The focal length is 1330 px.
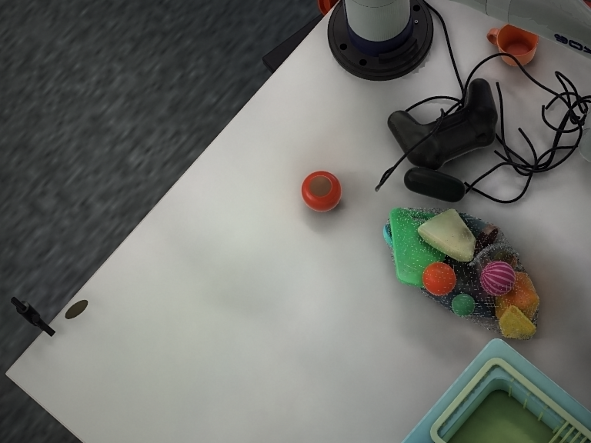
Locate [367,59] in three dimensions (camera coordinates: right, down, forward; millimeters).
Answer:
(106, -239, 1960)

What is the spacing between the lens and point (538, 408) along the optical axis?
169.0cm

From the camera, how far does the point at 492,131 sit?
1876 mm

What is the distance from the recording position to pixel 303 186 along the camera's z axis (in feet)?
6.171

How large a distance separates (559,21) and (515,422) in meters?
0.522

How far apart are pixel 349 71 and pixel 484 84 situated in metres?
0.202

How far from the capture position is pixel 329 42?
1.983 metres

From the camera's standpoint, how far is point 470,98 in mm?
1899

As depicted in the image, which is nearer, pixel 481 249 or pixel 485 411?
pixel 485 411

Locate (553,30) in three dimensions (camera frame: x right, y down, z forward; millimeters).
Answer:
(308, -228, 1588)

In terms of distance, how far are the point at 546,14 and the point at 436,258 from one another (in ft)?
1.282

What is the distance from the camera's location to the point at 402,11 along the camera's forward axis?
1875 millimetres

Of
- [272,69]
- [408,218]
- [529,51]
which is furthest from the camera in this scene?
[272,69]

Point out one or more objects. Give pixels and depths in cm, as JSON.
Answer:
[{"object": "red toy tomato", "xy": [322, 191], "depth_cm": 187.0}]

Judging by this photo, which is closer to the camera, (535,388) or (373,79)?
(535,388)

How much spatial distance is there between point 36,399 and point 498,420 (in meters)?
0.638

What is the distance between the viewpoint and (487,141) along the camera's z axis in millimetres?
1875

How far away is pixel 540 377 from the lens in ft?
5.551
